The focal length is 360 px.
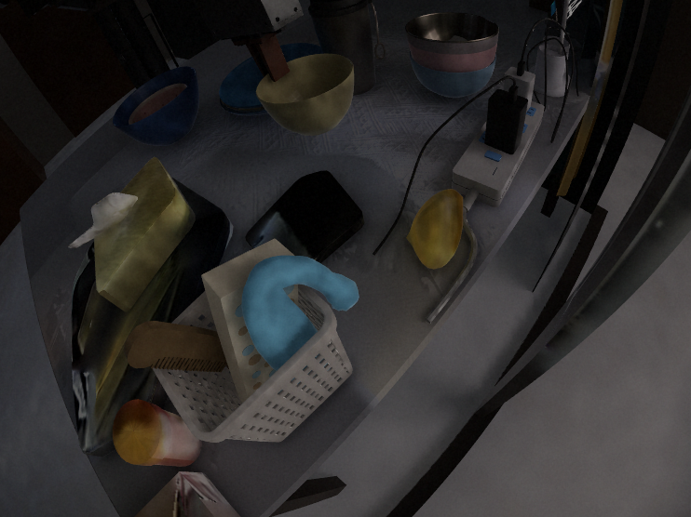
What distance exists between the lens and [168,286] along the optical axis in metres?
0.361

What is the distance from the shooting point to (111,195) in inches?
12.52

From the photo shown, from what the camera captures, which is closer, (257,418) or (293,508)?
(257,418)

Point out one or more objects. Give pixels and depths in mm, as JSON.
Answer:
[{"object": "pale yellow bowl", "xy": [314, 91], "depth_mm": 452}, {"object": "yellow tissue pack", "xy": [128, 243], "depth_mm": 339}, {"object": "white basket", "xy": [245, 428], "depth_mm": 206}, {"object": "wooden comb", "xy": [144, 343], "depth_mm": 184}]

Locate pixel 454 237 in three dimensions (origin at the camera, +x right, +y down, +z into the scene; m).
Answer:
(0.095, -0.018, 0.307)

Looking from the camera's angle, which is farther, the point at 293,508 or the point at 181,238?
the point at 293,508

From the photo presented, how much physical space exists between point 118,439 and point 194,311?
14.5 cm

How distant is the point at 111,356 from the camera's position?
32.7 cm

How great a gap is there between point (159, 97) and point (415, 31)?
46.0cm

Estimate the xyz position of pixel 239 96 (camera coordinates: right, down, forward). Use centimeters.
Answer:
(-18.2, -28.0, 56.6)

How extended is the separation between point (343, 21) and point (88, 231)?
0.413 m

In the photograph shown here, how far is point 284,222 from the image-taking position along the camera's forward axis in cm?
38.9

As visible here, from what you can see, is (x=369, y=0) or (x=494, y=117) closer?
(x=494, y=117)

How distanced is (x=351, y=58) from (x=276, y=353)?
1.405 ft

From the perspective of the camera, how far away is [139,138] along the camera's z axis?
0.504 m

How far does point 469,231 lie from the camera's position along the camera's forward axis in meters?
0.347

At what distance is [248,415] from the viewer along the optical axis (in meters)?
0.188

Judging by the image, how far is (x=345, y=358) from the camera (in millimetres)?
263
